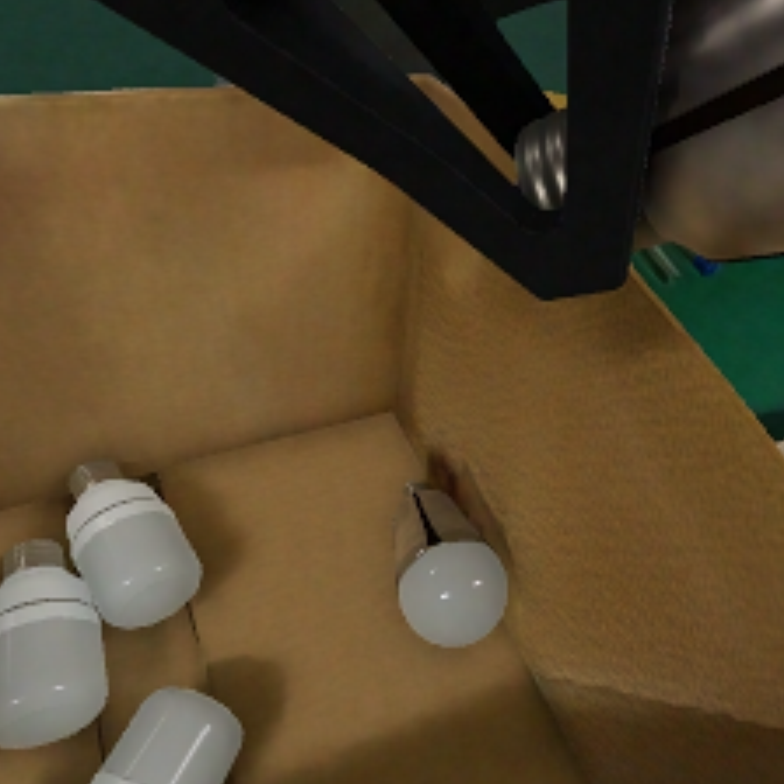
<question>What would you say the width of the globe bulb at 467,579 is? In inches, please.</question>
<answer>2.1</answer>
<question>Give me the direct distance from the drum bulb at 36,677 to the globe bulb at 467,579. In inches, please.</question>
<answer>7.5</answer>
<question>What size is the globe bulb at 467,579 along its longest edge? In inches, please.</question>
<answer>3.4</answer>
